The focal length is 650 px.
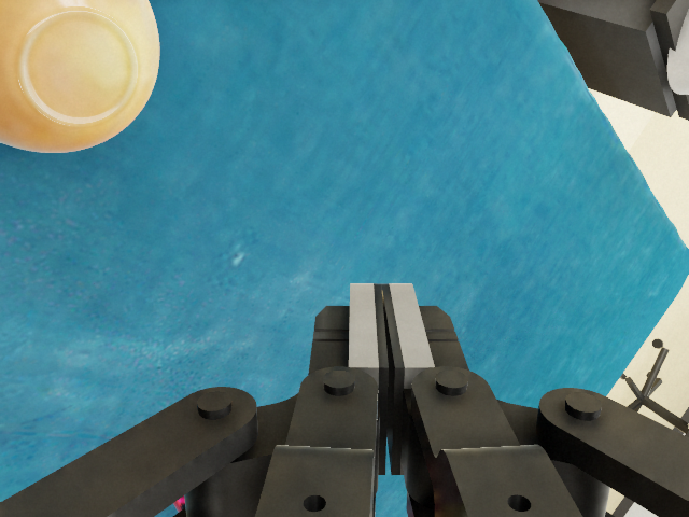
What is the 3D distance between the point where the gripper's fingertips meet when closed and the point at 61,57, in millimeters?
127

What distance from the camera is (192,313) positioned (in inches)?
13.74

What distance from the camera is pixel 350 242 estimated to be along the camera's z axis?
40.5cm

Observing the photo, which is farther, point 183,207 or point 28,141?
point 183,207

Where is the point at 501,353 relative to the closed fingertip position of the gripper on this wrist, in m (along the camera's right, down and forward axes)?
(0.145, 0.076, 0.494)

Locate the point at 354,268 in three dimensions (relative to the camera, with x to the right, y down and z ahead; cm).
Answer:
(0.7, 0.7, 42.0)

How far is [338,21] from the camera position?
317 mm

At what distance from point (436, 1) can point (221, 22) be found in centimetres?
13.3

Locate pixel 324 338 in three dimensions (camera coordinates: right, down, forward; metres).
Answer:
(-0.004, 0.015, 0.123)

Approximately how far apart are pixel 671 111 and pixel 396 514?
0.48m

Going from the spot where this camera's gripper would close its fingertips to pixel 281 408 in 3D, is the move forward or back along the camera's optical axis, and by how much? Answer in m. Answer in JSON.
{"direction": "back", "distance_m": 0.036}

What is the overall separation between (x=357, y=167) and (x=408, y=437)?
0.29m

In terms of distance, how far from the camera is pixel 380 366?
10.7cm

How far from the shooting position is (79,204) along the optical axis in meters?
0.28

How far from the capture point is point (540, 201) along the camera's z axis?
1.760 ft

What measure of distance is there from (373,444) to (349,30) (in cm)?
27.6

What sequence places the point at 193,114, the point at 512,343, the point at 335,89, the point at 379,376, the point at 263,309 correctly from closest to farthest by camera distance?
the point at 379,376
the point at 193,114
the point at 335,89
the point at 263,309
the point at 512,343

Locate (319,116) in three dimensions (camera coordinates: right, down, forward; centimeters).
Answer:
(-1.3, -7.4, 33.9)

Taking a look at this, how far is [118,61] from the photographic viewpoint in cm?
19.9

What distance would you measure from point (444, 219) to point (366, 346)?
1.163 feet

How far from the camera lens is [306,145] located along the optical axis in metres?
0.34

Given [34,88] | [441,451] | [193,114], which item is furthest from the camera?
[193,114]

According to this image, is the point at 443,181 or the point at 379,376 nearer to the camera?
the point at 379,376

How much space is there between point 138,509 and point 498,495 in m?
0.04

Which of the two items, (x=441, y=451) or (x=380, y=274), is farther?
(x=380, y=274)

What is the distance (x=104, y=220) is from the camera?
289 mm

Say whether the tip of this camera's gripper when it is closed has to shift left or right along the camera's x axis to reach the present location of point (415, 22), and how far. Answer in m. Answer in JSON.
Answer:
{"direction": "right", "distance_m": 0.030}
